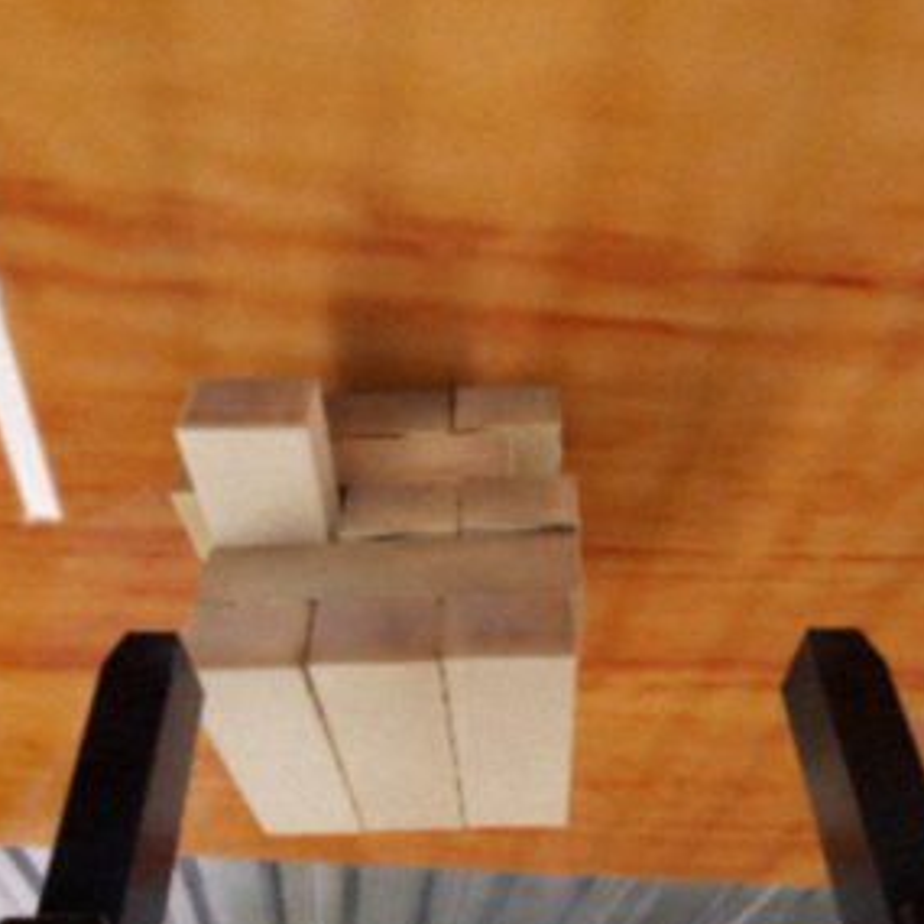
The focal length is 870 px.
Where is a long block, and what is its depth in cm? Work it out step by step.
Pixel: (235, 474)
Opposite edges: (185, 464), (333, 458)
Size in the image = √((333 - 185)² + (464 - 458)²) = 148 px
Actual size ≈ 2.8 cm
Depth = focal length × actual size / size in the image = 870 × 2.8 / 148 = 16.5 cm
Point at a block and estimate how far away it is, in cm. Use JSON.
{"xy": [248, 653], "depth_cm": 15.8}
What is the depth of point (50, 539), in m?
0.246
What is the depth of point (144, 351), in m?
0.198
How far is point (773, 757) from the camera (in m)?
0.343
